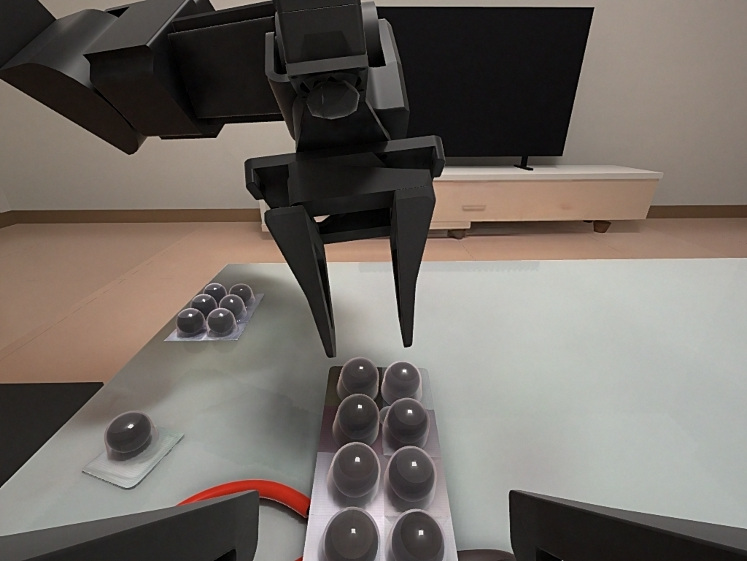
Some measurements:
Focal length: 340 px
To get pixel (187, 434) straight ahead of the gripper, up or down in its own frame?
down
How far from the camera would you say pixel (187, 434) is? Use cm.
21.7 centimeters
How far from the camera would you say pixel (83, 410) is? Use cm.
23.6 centimeters
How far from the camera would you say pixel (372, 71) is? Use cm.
18.1 centimeters
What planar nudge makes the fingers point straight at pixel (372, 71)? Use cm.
left by 0.3 centimeters, up by 18.2 centimeters
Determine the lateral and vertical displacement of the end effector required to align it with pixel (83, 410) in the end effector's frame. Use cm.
left by 20.5 centimeters, down by 1.5 centimeters
